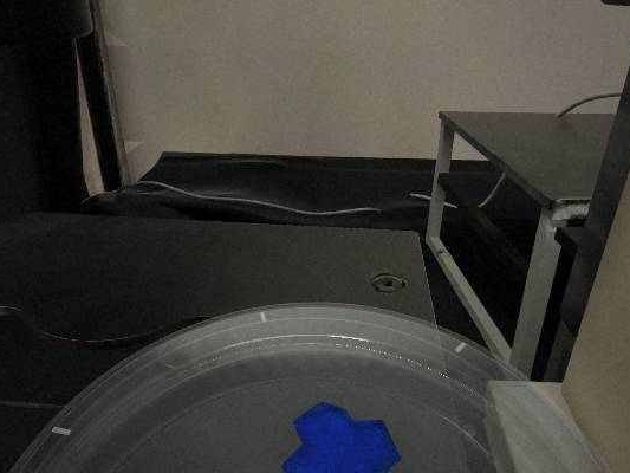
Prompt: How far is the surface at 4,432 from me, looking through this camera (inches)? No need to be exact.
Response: ~4 inches

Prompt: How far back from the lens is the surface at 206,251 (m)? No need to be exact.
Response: ~0.18 metres

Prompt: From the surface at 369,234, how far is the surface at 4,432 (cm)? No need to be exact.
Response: ~13 centimetres

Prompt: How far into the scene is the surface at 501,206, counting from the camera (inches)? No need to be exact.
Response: ~28 inches

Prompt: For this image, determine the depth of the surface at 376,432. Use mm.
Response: ~80 millimetres

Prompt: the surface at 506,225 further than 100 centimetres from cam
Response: no

